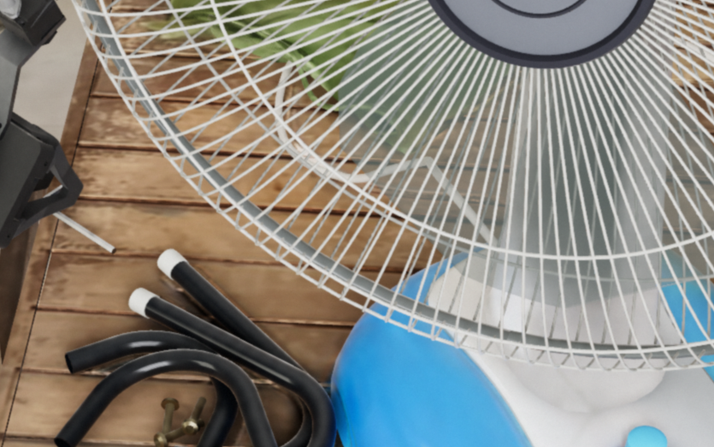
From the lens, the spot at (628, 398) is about 97 cm away.
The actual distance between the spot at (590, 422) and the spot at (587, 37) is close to 31 cm.
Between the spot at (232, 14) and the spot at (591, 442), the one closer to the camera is the spot at (591, 442).
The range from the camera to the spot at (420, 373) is 99 cm.
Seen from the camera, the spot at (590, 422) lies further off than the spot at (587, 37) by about 25 cm.
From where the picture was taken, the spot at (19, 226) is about 108 cm away.
